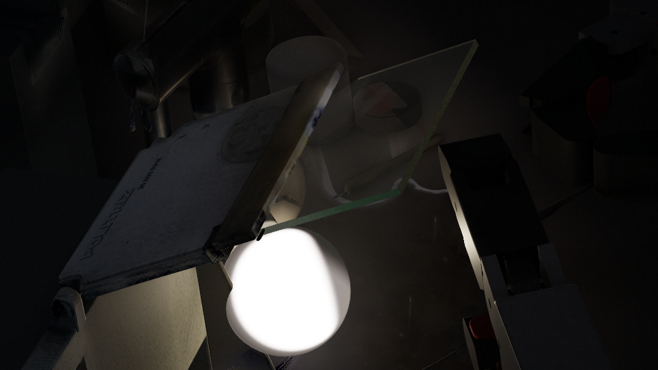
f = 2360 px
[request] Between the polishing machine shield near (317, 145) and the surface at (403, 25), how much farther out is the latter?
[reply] Approx. 2.7 feet
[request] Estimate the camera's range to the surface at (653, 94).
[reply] Approx. 6.6 feet
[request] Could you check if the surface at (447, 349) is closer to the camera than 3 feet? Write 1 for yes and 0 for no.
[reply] 0
